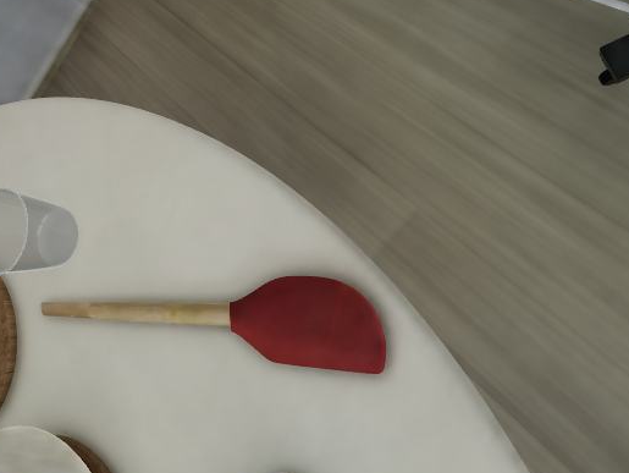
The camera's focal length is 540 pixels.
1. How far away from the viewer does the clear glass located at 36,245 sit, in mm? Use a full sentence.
The distance from the camera to the clear glass located at 36,245 comes out to 419mm.
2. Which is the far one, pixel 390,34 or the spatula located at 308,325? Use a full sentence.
Between the spatula located at 308,325 and pixel 390,34, the one that lies farther from the camera is pixel 390,34.
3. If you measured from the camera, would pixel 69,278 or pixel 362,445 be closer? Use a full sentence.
From the camera's viewpoint, the closer of pixel 69,278 and pixel 362,445 is pixel 362,445.
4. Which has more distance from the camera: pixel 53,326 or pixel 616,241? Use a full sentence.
Given pixel 616,241 and pixel 53,326, the farther one from the lens is pixel 616,241.
